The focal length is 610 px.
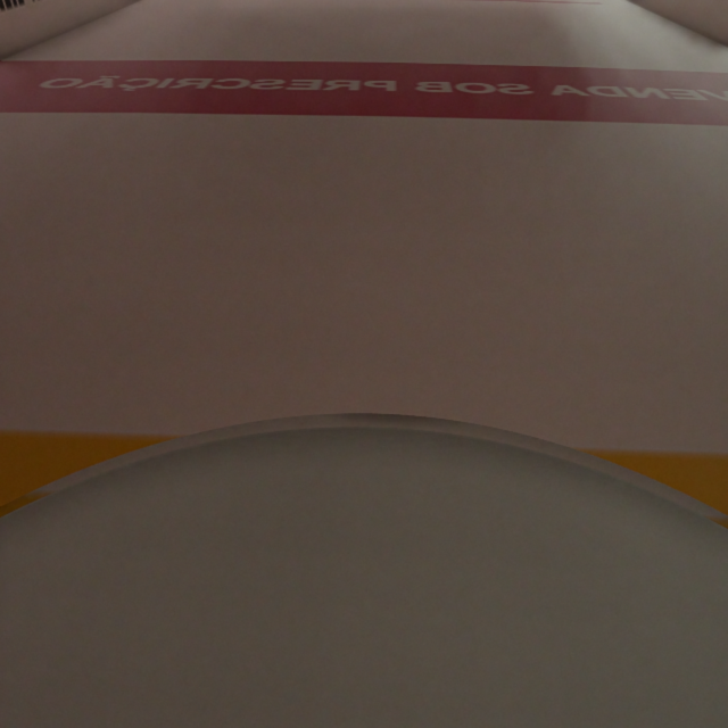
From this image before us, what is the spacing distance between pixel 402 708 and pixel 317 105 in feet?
0.125

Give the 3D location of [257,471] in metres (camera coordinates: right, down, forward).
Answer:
(-0.008, 0.008, 0.045)

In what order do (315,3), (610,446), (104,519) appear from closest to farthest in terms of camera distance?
(610,446)
(104,519)
(315,3)

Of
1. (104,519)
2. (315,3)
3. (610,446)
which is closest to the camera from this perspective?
(610,446)

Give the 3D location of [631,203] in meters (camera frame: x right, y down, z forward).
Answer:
(0.013, -0.008, 0.030)

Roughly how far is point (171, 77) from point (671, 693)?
54 millimetres

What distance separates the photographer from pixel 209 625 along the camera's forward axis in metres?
0.036

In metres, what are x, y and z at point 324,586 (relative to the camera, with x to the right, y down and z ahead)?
(-0.002, 0.014, 0.038)

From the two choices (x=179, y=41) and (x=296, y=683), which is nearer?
(x=296, y=683)

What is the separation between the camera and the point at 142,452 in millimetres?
17

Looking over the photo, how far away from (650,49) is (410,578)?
0.182 feet

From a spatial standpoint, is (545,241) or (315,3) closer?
(545,241)

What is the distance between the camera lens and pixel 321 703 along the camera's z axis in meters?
0.033

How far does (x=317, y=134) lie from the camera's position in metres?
0.038

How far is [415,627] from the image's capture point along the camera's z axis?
0.118ft

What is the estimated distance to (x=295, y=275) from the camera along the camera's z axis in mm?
24

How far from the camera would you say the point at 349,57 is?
0.180 feet

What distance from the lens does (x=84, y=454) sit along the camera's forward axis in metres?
0.017

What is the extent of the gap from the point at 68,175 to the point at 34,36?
0.130 feet

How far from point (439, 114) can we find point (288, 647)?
35 millimetres

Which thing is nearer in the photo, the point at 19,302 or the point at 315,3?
the point at 19,302

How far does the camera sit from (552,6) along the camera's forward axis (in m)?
0.083

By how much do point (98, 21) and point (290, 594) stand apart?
2.73 inches
